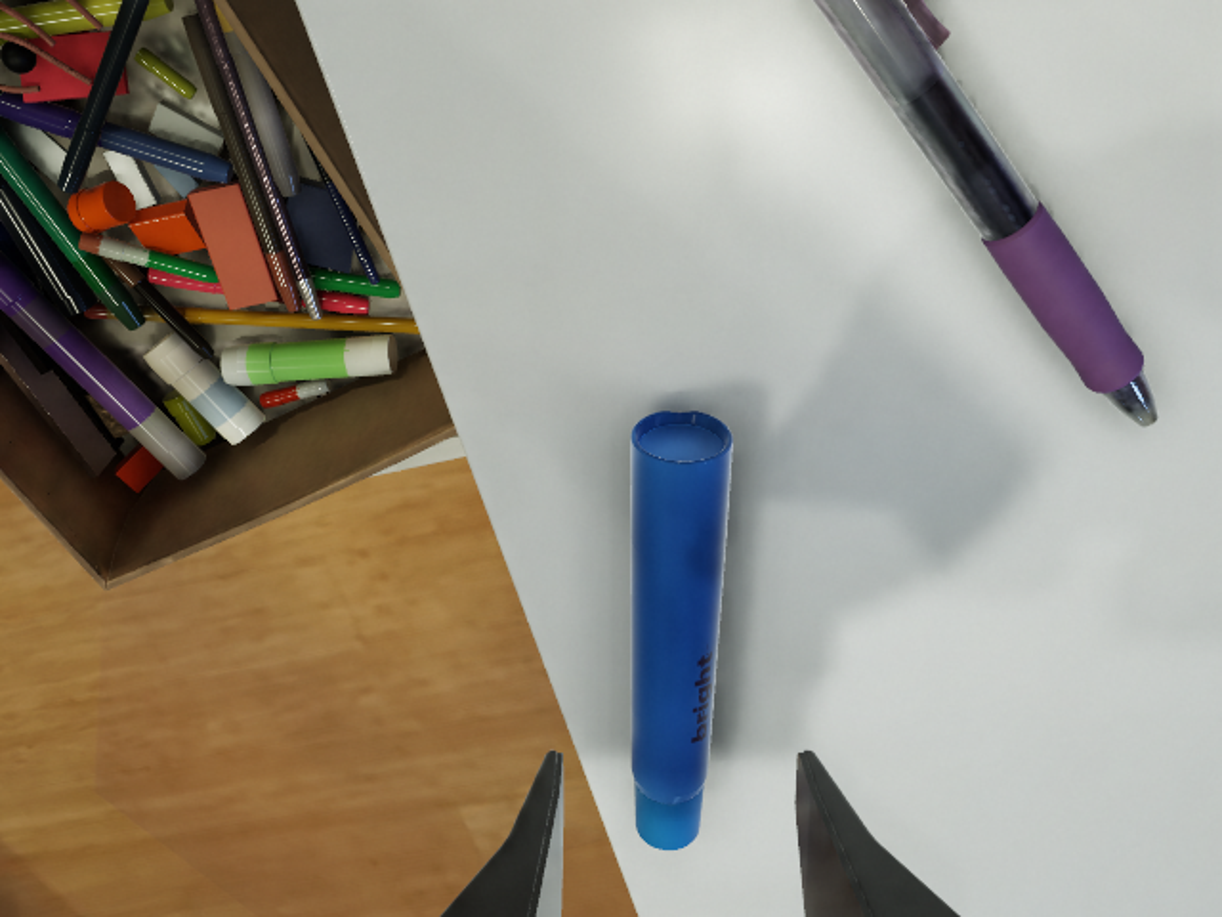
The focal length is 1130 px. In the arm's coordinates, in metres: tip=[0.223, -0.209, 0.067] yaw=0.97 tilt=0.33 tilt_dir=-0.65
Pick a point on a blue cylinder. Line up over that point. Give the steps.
Blue cylinder: at (669, 600)
Spot straight below the gripper: (672, 625)
Offset right in the image ≈ -0.001 m
Offset up in the image ≈ 0.007 m
Image right, in the arm's axes = (cos(yaw), sin(yaw)) = (cos(0.97), sin(0.97)) = (0.565, 0.825)
Image up, in the arm's axes = (-sin(yaw), cos(yaw)) = (-0.825, 0.565)
Move = offset right × image right + offset up × image up = -0.001 × (0.565, 0.825) + 0.007 × (-0.825, 0.565) = (-0.006, 0.003) m
Target = tip + move = (0.223, -0.209) + (-0.006, 0.003) = (0.217, -0.206) m
Length of the move = √((-0.006)² + 0.003²) = 0.007 m
Lined up already (within 0.02 m)? 0.007 < 0.02, so yes
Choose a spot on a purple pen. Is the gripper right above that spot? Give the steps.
Purple pen: at (1032, 258)
Spot straight below the gripper: (672, 625)
Offset right in the image ≈ 0.060 m
Offset up in the image ≈ 0.080 m
Image right, in the arm's axes = (cos(yaw), sin(yaw)) = (cos(0.97), sin(0.97)) = (0.565, 0.825)
Image up, in the arm's axes = (-sin(yaw), cos(yaw)) = (-0.825, 0.565)
Move = offset right × image right + offset up × image up = 0.060 × (0.565, 0.825) + 0.080 × (-0.825, 0.565) = (-0.032, 0.095) m
Target = tip + move = (0.223, -0.209) + (-0.032, 0.095) = (0.191, -0.114) m
Length of the move = √((-0.032)² + 0.095²) = 0.100 m
Lined up (within 0.02 m)? 0.100 ≥ 0.02, so no
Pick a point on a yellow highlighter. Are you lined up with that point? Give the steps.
Yellow highlighter: at (44, 14)
Spot straight below the gripper: (672, 625)
Offset right in the image ≈ -0.234 m
Offset up in the image ≈ 0.062 m
Image right, in the arm's axes = (cos(yaw), sin(yaw)) = (cos(0.97), sin(0.97)) = (0.565, 0.825)
Image up, in the arm's axes = (-sin(yaw), cos(yaw)) = (-0.825, 0.565)
Move = offset right × image right + offset up × image up = -0.234 × (0.565, 0.825) + 0.062 × (-0.825, 0.565) = (-0.183, -0.158) m
Target = tip + move = (0.223, -0.209) + (-0.183, -0.158) = (0.040, -0.367) m
Length of the move = √((-0.183)² + (-0.158)²) = 0.242 m
Lined up (within 0.02 m)? 0.242 ≥ 0.02, so no
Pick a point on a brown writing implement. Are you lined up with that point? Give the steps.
Brown writing implement: at (279, 272)
Spot straight below the gripper: (672, 625)
Offset right in the image ≈ -0.160 m
Offset up in the image ≈ -0.041 m (as if seen from straight overhead; perspective puts the point's pixel above the landing spot)
Image right, in the arm's axes = (cos(yaw), sin(yaw)) = (cos(0.97), sin(0.97)) = (0.565, 0.825)
Image up, in the arm's axes = (-sin(yaw), cos(yaw)) = (-0.825, 0.565)
Move = offset right × image right + offset up × image up = -0.160 × (0.565, 0.825) + (-0.041) × (-0.825, 0.565) = (-0.057, -0.155) m
Target = tip + move = (0.223, -0.209) + (-0.057, -0.155) = (0.166, -0.364) m
Length of the move = √((-0.057)² + (-0.155)²) = 0.165 m
Lined up (within 0.02 m)? 0.165 ≥ 0.02, so no
